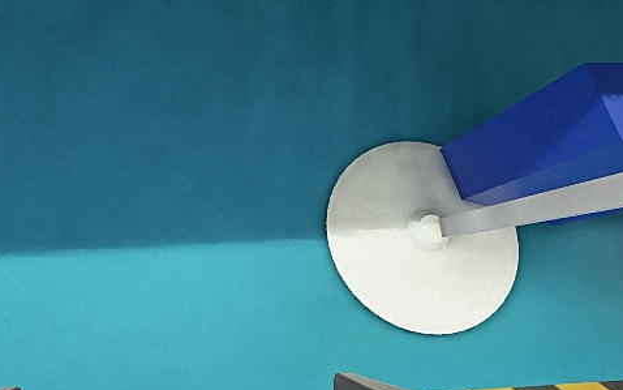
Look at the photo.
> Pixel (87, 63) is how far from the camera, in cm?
104.3 cm from the camera.
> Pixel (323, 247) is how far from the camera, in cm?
109.2 cm from the camera.
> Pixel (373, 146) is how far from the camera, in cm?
116.3 cm from the camera.
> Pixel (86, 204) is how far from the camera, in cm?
98.7 cm from the camera.
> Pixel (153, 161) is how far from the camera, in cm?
103.8 cm from the camera.
